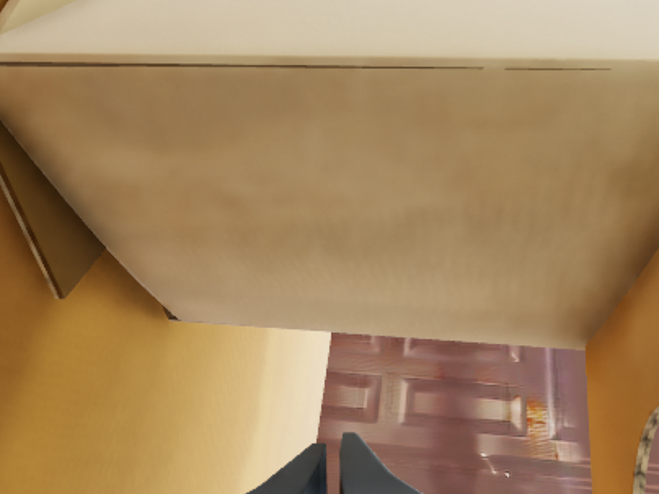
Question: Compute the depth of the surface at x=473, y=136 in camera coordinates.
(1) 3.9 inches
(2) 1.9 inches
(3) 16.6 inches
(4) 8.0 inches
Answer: (1)

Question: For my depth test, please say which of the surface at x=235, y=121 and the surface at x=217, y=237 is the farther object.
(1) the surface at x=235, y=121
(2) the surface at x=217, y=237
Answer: (2)

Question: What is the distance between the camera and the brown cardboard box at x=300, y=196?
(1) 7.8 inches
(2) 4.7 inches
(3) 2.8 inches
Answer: (2)

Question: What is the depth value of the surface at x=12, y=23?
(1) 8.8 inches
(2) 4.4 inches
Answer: (2)

